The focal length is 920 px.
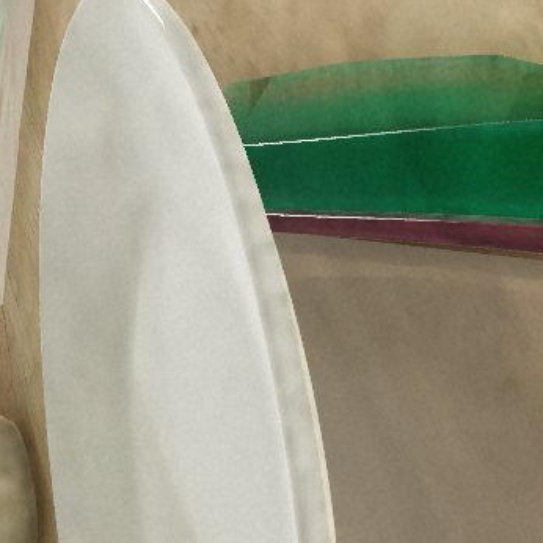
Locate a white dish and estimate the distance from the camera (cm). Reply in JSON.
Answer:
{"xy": [196, 493], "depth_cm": 16.5}

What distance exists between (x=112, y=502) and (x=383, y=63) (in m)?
0.136

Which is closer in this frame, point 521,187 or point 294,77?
point 521,187

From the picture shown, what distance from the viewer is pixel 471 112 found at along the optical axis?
0.372 ft

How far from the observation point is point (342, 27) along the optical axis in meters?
0.141

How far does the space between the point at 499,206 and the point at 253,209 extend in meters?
0.032

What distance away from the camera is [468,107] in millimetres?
114

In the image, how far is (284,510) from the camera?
125 millimetres

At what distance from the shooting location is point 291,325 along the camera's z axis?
0.090 metres

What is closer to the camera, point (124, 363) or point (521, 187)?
point (521, 187)

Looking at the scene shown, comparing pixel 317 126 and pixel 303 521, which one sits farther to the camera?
pixel 317 126

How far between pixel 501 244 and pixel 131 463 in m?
0.130

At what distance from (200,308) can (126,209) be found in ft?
0.136

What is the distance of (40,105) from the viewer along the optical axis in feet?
0.929

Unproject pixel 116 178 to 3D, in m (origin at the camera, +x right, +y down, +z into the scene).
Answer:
(-0.031, -0.018, 0.187)

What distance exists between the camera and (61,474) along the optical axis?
23.8cm

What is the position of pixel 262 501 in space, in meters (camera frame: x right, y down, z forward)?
(-0.001, 0.034, 0.133)

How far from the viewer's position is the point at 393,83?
127 mm
